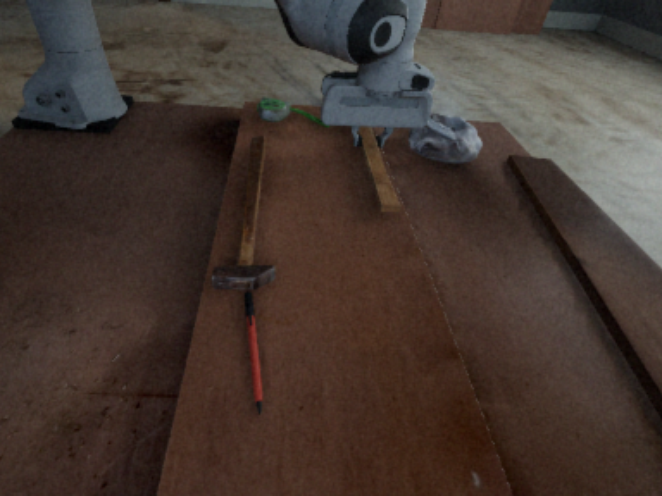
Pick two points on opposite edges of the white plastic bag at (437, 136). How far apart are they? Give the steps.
Physical size ~ 16.2 cm
Endpoints: (408, 133), (482, 143)
Size in pixels = sqrt((482 - 408)**2 + (143 - 133)**2) = 75 px
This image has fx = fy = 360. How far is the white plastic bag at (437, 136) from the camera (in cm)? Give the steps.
Depth = focal length * physical size / size in pixels = 360 * 16.2 / 75 = 77.8 cm
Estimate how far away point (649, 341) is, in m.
0.464
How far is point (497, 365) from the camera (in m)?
0.448
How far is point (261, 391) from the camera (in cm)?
35.9
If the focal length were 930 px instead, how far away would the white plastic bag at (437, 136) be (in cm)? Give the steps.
Depth = focal length * physical size / size in pixels = 930 * 16.2 / 75 = 200.9 cm
